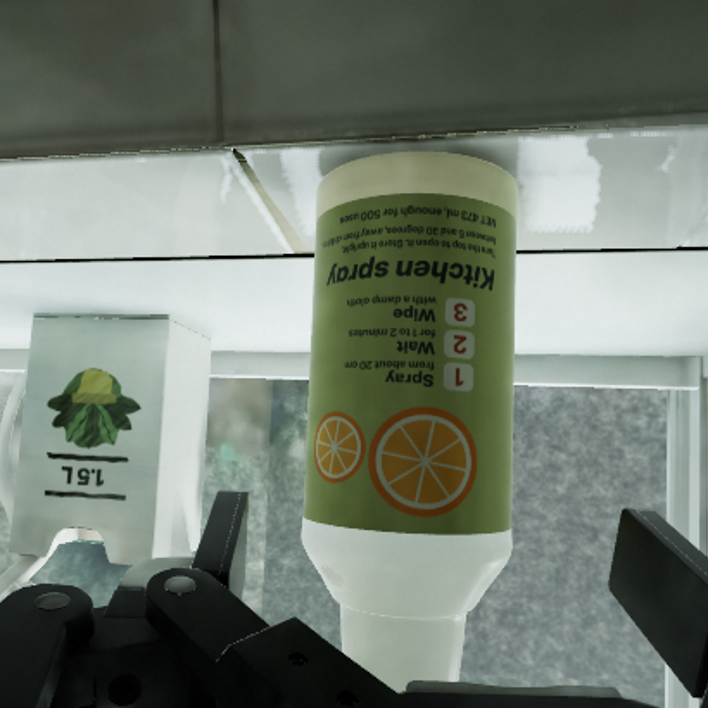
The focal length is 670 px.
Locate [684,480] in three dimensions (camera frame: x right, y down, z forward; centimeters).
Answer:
(28.0, 10.8, 58.0)

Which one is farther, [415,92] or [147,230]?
[147,230]

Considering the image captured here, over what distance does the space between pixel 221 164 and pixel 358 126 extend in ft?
0.159

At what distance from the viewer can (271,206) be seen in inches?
10.28

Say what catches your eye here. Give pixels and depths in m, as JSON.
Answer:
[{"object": "kitchen spray bottle", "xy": [379, 411], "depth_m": 0.193}, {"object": "white jug", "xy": [106, 410], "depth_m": 0.466}]

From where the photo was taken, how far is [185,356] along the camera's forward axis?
499 mm

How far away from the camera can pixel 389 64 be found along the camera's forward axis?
205mm

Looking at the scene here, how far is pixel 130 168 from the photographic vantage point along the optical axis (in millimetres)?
228

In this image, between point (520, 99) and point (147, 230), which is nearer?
point (520, 99)

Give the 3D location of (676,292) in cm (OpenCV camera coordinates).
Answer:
(16.7, -3.2, 36.0)

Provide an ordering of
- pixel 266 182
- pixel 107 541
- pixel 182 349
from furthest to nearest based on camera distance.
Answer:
1. pixel 182 349
2. pixel 107 541
3. pixel 266 182

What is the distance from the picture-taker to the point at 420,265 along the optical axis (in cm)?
19.7

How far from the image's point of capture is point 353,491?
19.3 centimetres

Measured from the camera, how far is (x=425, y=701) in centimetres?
8.5

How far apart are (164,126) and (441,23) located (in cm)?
9.1

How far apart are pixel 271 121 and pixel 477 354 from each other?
3.77 inches

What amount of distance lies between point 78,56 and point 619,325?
361 millimetres

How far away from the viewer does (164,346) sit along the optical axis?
0.466 m
